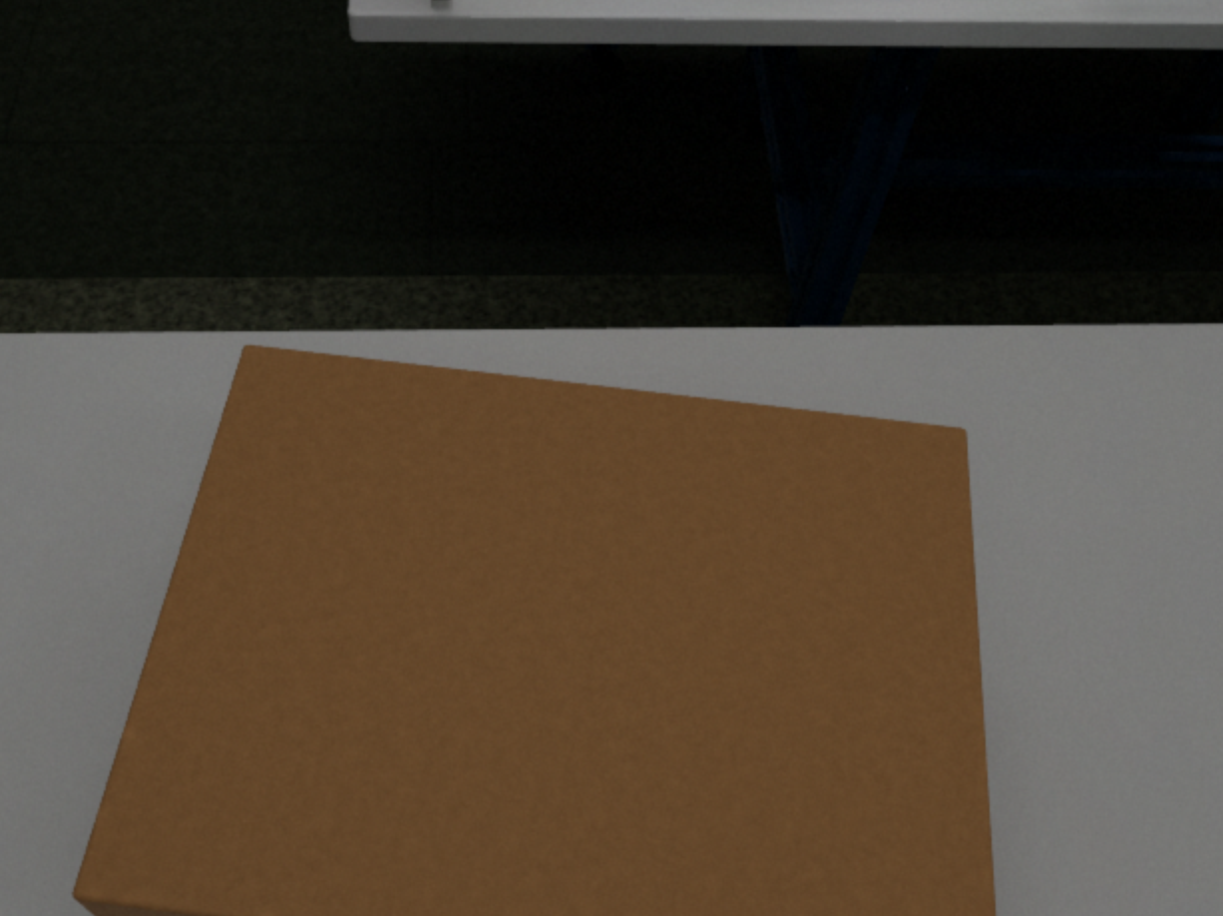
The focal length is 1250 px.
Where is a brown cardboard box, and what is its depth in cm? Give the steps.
Pixel: (491, 799)
Opposite edges: (149, 643), (985, 754)
Apparent size = √((985 - 149)² + (754 - 643)²) = 843 px
True size ≈ 25.9 cm
Distance from the camera = focal length × true size / apparent size = 1250 × 25.9 / 843 = 38.4 cm
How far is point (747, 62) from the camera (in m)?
1.628
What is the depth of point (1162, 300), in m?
1.559
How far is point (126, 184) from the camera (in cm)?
161.2
